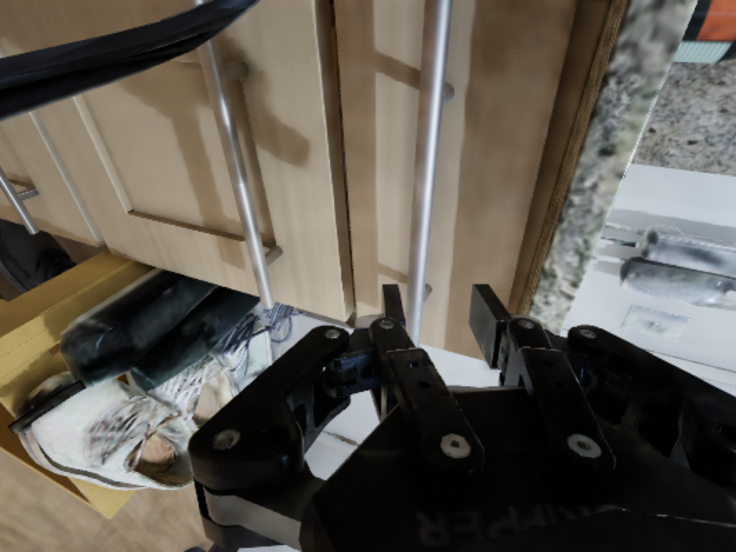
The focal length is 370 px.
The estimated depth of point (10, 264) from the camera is 58.0 centimeters.
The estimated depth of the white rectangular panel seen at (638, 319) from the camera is 83.7 centimeters.
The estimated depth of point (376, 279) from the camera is 27.0 centimeters.
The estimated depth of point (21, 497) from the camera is 78.9 centimeters.
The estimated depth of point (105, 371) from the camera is 32.5 centimeters.
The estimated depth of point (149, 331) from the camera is 35.5 centimeters.
